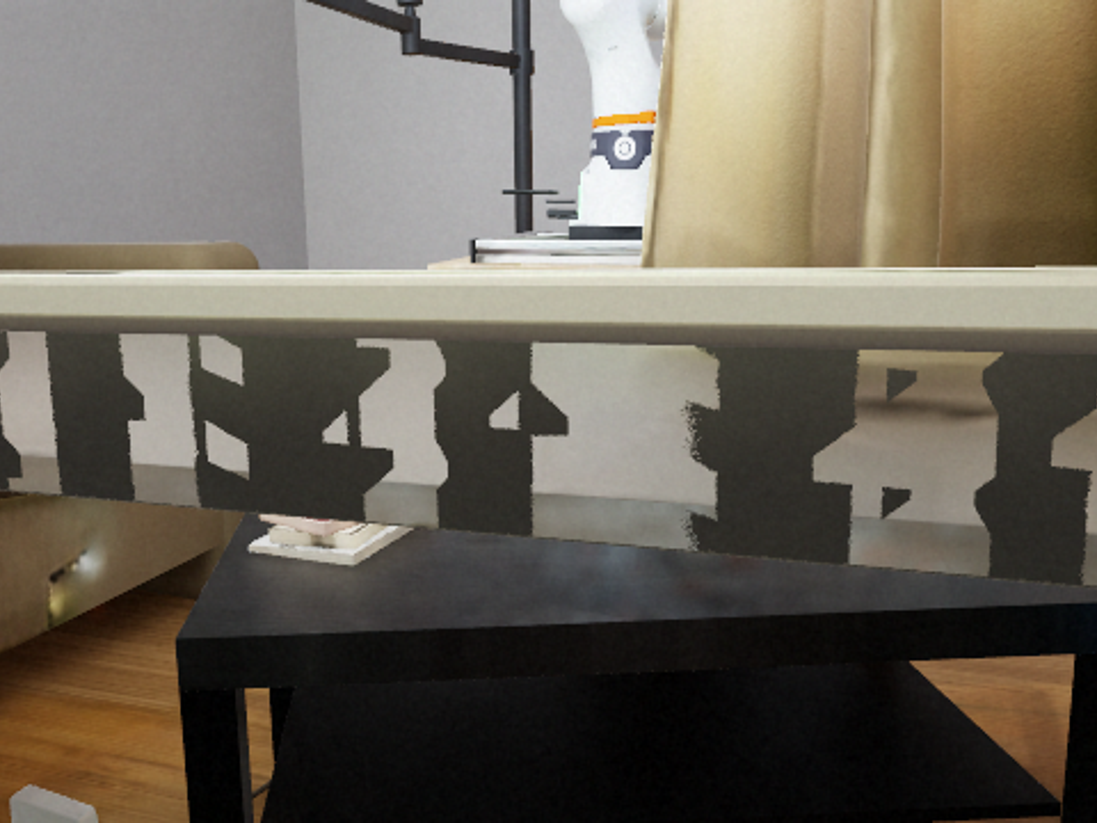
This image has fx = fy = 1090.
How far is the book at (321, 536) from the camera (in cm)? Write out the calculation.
True size ≈ 11.4 cm
Opposite edges: (270, 536), (374, 536)
Size in pixels = 374 - 270 = 104 px
Distance = focal length * true size / size in pixels = 1090 * 11.4 / 104 = 119.5 cm
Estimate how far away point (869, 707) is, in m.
1.295
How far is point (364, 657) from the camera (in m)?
0.973
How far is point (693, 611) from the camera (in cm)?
99.5
